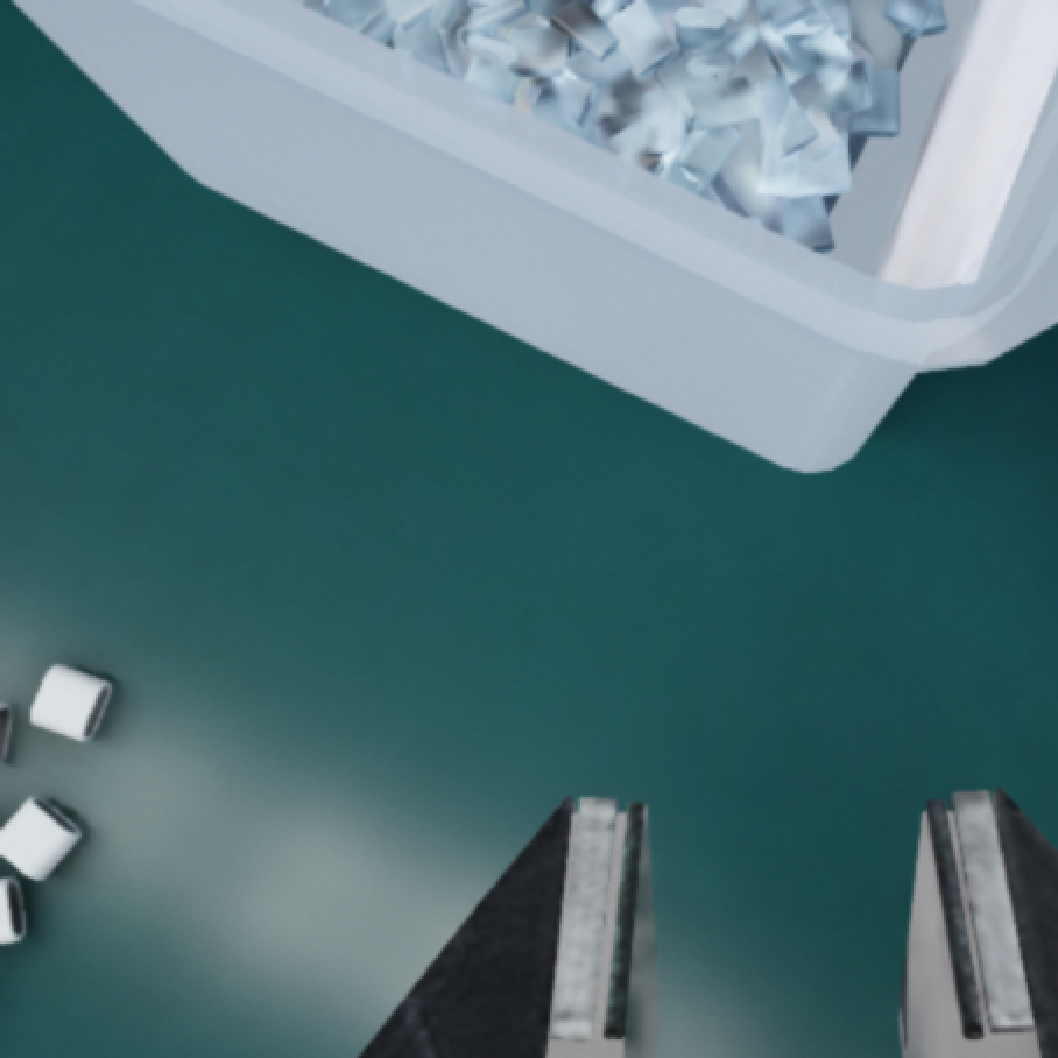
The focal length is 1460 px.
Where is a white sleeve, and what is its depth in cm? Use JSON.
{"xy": [71, 700], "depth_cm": 24.5}
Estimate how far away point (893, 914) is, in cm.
25.0
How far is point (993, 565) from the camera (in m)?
0.258
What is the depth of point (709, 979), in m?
0.248
